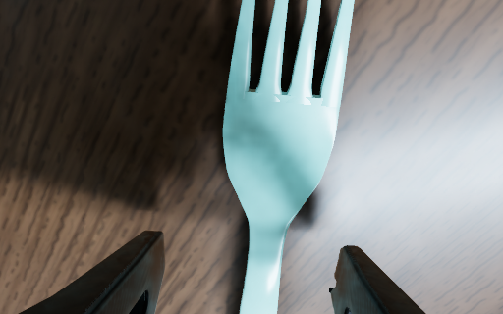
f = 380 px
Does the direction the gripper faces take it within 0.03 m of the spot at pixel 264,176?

yep

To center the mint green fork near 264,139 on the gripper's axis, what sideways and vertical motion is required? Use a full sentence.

The gripper should go 0.003 m to the right and 0.027 m up.

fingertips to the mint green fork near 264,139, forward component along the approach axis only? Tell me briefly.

Something like 0.012 m.

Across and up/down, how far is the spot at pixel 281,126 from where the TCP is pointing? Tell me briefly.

I'd say 0.007 m to the right and 0.031 m up.

